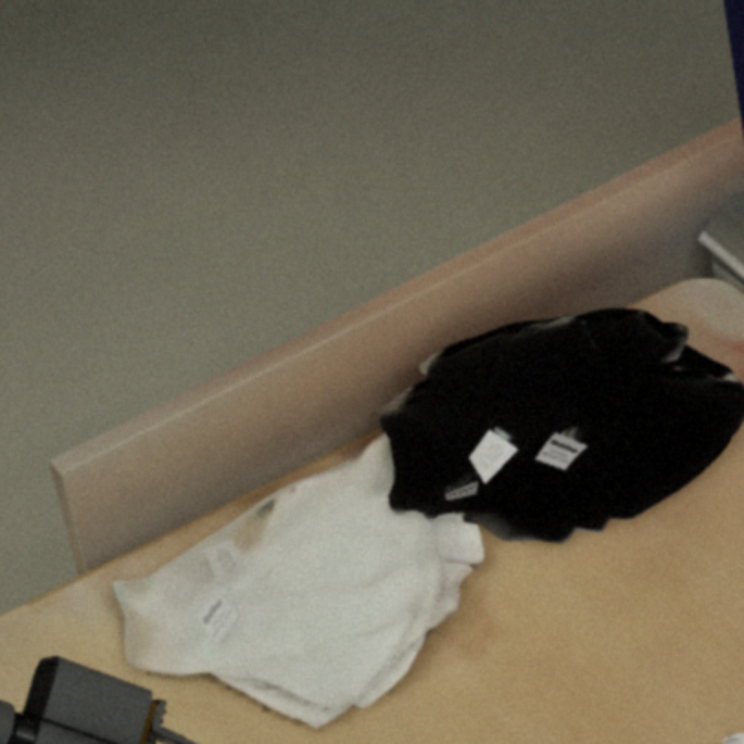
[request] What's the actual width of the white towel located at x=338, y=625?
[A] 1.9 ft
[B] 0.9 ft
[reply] B
